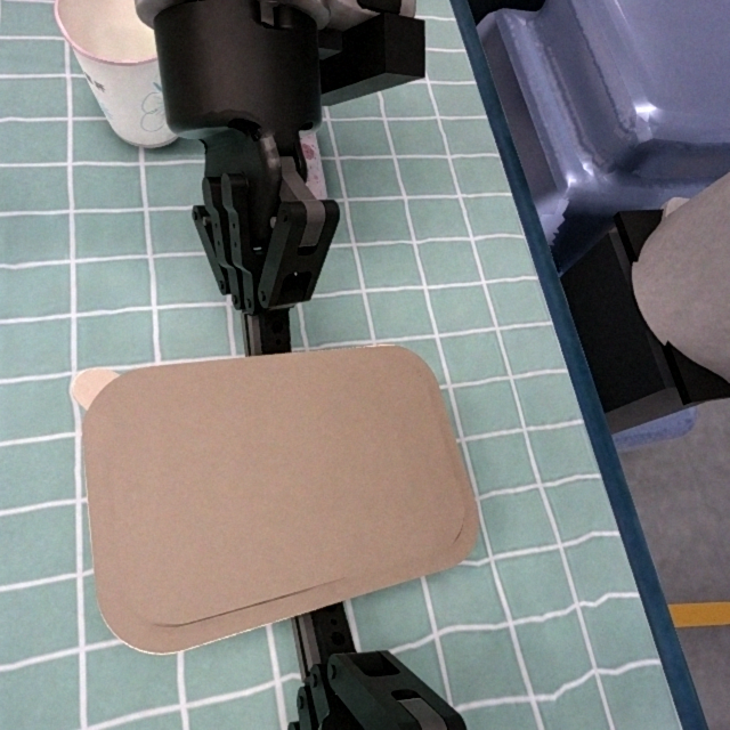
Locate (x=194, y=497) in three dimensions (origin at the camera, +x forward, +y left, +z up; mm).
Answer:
(238, 75, -59)

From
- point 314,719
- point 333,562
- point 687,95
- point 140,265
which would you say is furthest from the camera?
point 687,95

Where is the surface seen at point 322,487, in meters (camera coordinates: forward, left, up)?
(0.262, 0.021, -0.059)

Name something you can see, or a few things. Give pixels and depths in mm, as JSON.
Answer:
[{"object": "beige lid", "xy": [177, 457], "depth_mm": 242}]

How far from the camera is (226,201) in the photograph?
25.7 centimetres

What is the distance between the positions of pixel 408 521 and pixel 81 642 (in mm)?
187

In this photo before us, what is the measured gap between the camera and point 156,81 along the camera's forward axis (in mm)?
342

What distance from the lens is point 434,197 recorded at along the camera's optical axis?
43.3 cm

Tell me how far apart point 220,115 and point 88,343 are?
0.183 meters

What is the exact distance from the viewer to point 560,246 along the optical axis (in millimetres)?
615

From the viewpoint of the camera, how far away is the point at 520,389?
390 mm

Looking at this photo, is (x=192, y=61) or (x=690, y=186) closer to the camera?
(x=192, y=61)

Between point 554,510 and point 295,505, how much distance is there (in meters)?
0.198

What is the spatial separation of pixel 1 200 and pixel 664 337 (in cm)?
49.2

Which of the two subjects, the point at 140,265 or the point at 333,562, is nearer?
the point at 333,562

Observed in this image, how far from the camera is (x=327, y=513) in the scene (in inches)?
10.13

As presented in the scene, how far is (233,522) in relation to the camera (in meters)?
0.240

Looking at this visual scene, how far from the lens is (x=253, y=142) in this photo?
24.0 centimetres
